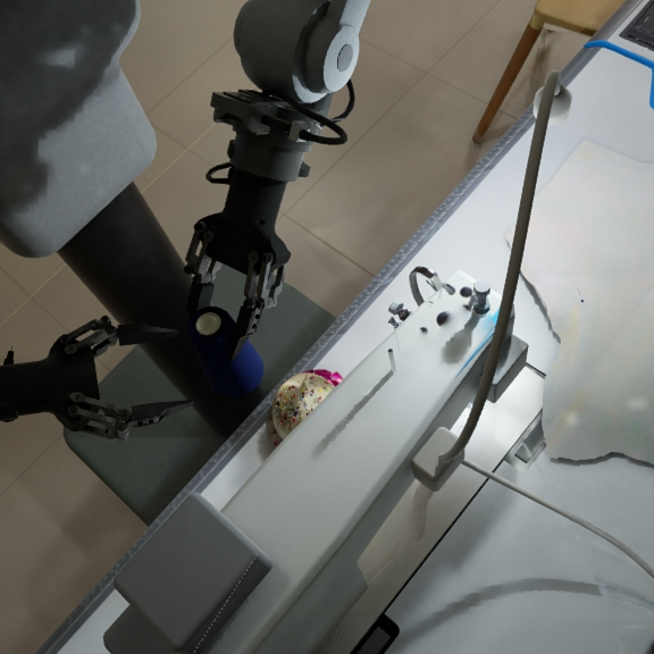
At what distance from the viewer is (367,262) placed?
6.447 feet

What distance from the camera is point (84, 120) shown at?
2.495 ft

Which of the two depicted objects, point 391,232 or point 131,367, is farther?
point 391,232

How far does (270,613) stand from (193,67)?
209.0cm

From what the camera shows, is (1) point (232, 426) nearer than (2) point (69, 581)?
Yes

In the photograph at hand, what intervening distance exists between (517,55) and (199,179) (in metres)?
0.933

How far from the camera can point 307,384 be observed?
0.915 meters

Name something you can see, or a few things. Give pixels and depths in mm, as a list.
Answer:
- navy thread cone [209,321]: 729 mm
- sewing machine [226,628]: 649 mm

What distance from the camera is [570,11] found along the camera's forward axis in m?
1.660

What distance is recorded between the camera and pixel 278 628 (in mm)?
661

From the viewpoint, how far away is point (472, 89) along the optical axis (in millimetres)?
2175

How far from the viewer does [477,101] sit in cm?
215.1

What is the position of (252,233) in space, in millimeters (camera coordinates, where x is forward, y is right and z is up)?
(681, -67, 84)

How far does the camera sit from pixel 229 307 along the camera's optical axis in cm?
165.2

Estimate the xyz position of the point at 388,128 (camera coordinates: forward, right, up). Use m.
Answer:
(2.159, 0.176, 0.564)

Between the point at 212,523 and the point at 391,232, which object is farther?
the point at 391,232

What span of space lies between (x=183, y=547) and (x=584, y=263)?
2.051ft

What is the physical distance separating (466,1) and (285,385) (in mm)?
1844
